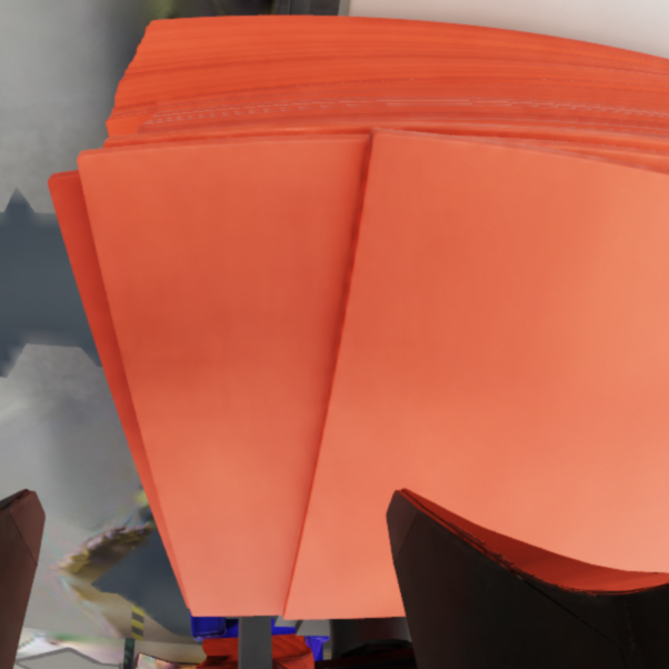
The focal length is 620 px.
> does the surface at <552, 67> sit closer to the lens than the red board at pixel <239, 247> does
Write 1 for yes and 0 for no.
0
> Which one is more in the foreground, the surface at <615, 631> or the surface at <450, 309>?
The surface at <615, 631>.
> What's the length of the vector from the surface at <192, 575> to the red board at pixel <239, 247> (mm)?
159 mm.
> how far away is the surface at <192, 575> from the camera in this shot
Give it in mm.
237 mm.
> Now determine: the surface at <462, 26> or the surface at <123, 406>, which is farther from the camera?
The surface at <462, 26>.
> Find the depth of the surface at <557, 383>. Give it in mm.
176 mm.
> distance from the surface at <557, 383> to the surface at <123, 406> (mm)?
131 mm.
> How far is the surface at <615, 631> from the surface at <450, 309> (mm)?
100 mm.
